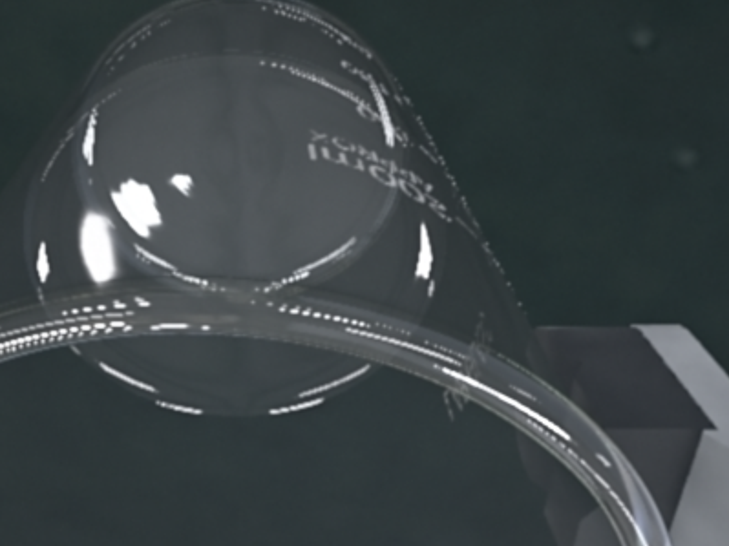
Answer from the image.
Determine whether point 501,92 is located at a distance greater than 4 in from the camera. yep
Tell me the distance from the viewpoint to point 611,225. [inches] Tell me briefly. About 8.1 in.
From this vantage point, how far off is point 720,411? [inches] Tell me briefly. 2.9 in from the camera.
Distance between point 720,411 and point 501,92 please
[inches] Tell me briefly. Straight line: 4.8 in.
